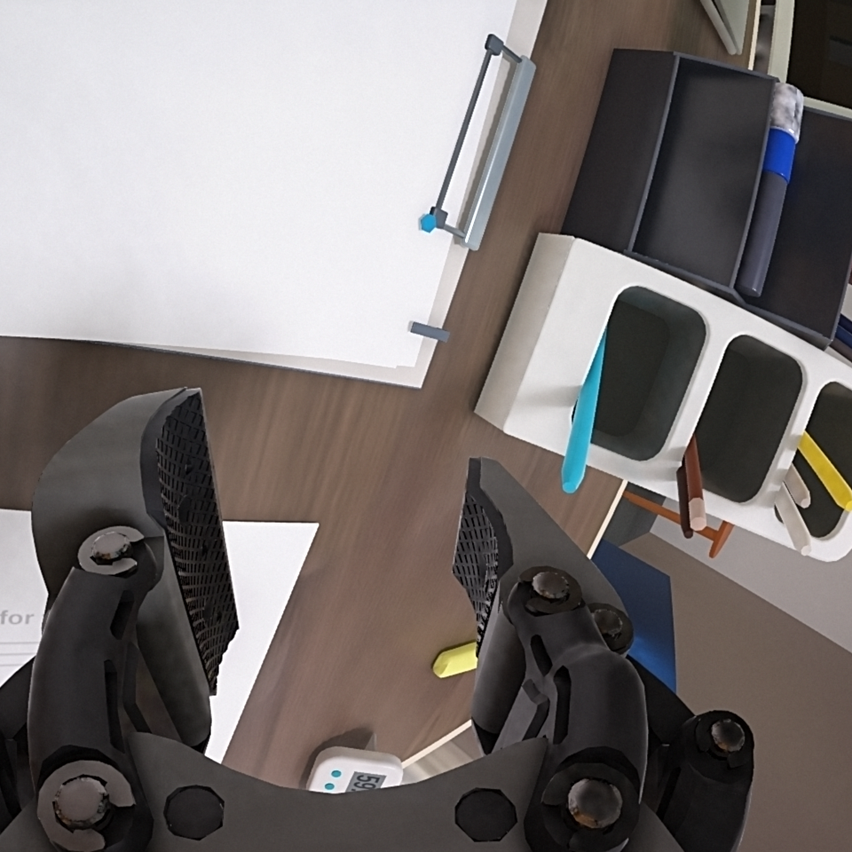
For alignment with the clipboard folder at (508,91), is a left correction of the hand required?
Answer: No.
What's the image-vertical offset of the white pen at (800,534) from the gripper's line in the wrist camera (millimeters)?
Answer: down by 72
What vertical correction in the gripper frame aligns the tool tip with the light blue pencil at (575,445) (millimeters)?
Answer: down by 45
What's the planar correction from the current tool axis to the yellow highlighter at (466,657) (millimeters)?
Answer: right by 95 / down by 289
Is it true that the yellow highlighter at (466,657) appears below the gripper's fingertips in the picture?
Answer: Yes.
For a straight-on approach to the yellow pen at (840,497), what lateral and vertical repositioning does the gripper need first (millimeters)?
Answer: right by 215 / down by 44
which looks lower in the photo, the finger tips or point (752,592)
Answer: Point (752,592).
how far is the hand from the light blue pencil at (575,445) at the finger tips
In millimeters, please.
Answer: 136
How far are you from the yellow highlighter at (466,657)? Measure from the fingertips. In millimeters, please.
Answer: 347
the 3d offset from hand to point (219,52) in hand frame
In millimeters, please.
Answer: left by 36 / up by 98 / forward by 72
